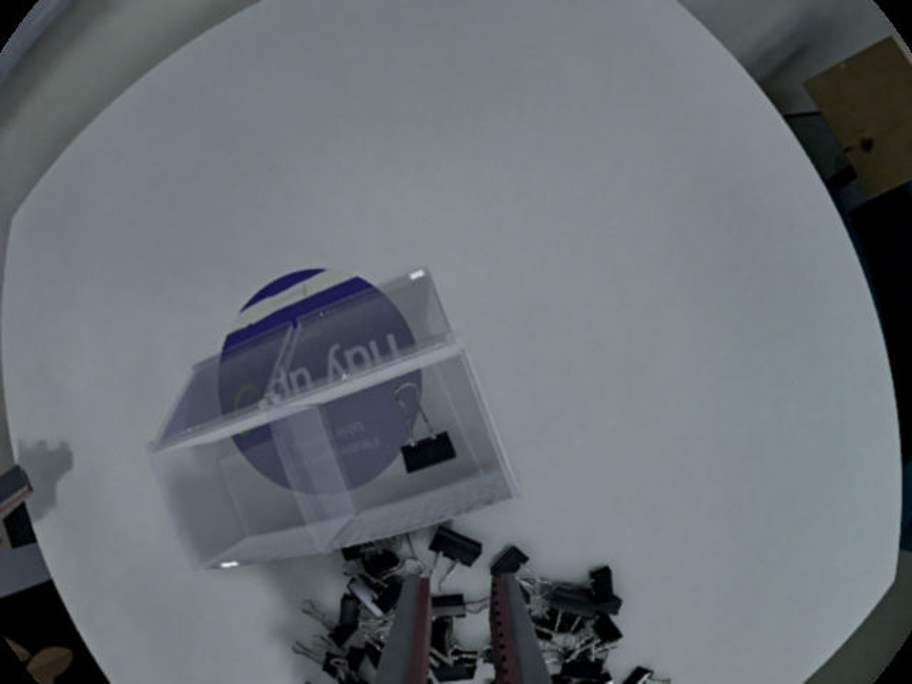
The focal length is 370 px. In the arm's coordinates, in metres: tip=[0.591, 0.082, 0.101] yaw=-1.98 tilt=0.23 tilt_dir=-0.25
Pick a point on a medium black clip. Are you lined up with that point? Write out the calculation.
Medium black clip: at (586, 609)
Where the gripper would land: (464, 515)
Error right in the picture ≈ 0.064 m
Error up in the picture ≈ -0.052 m
Picture right, in the arm's axes = (cos(yaw), sin(yaw)) = (cos(-1.98), sin(-1.98)) = (-0.398, -0.917)
Picture up, in the arm's axes = (-sin(yaw), cos(yaw)) = (0.917, -0.398)
Move = error right · picture right + error up · picture up = 0.064 · (-0.398, -0.917) + (-0.052) · (0.917, -0.398) = (-0.073, -0.038) m
Goal = tip + move = (0.591, 0.082) + (-0.073, -0.038) = (0.518, 0.044) m
Distance to move = √((-0.073)² + (-0.038)²) = 0.082 m
Lined up (within 0.02 m)? 0.082 ≥ 0.02, so no
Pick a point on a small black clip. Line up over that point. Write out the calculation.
Small black clip: at (604, 634)
Where the gripper would land: (464, 515)
Error right in the picture ≈ 0.076 m
Error up in the picture ≈ -0.070 m
Picture right, in the arm's axes = (cos(yaw), sin(yaw)) = (cos(-1.98), sin(-1.98)) = (-0.398, -0.917)
Picture up, in the arm's axes = (-sin(yaw), cos(yaw)) = (0.917, -0.398)
Move = error right · picture right + error up · picture up = 0.076 · (-0.398, -0.917) + (-0.070) · (0.917, -0.398) = (-0.094, -0.042) m
Goal = tip + move = (0.591, 0.082) + (-0.094, -0.042) = (0.497, 0.040) m
Distance to move = √((-0.094)² + (-0.042)²) = 0.103 m
Lined up already (within 0.02 m)? 0.103 ≥ 0.02, so no
